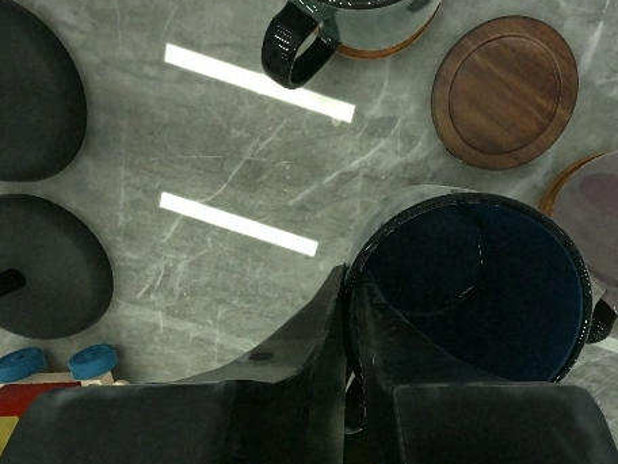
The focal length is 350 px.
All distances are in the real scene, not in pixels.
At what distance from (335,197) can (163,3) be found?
0.529 feet

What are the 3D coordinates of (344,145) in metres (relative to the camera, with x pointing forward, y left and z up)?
(0.245, -0.027, 0.058)

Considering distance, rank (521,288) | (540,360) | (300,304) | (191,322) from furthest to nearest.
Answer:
(191,322) > (300,304) > (521,288) > (540,360)

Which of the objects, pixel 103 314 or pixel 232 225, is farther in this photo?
pixel 103 314

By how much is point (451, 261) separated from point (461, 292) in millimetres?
20

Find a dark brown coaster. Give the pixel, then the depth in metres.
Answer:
(503, 76), 0.211 metres

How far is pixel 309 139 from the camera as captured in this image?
248 mm

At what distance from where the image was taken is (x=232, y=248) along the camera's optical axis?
11.06 inches

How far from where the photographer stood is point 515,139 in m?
0.22

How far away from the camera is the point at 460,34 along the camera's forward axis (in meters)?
0.21

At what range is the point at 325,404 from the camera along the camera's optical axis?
8.0cm

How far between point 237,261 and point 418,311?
0.15 metres

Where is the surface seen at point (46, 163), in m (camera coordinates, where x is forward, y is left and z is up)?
(0.270, 0.173, 0.045)

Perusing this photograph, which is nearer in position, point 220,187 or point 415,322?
point 415,322

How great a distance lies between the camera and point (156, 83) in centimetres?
25.7

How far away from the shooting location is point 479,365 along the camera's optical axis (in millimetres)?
147

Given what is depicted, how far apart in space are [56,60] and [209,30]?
0.317ft

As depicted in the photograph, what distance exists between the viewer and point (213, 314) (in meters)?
0.30
